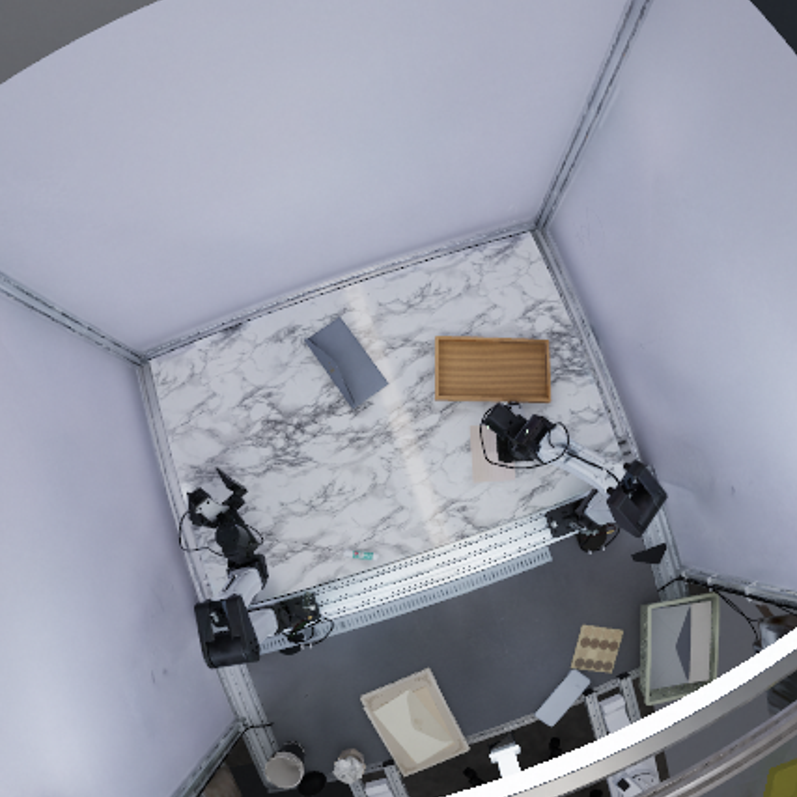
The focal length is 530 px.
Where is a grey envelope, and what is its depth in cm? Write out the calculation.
Pixel: (333, 349)
Edges: (323, 328), (371, 397)
Span in the image = √((371 − 323)² + (397 − 328)²) = 84 px
Real span ≈ 21.9 cm
Distance = focal length × real span / span in the image = 530 × 21.9 / 84 = 138.2 cm
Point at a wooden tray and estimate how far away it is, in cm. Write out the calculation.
Pixel: (476, 359)
Edges: (438, 369), (545, 369)
Span in the image = 545 − 438 = 107 px
Real span ≈ 27.2 cm
Distance = focal length × real span / span in the image = 530 × 27.2 / 107 = 134.7 cm
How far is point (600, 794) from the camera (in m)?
1.751
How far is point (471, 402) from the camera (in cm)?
130.3
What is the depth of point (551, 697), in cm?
117.9
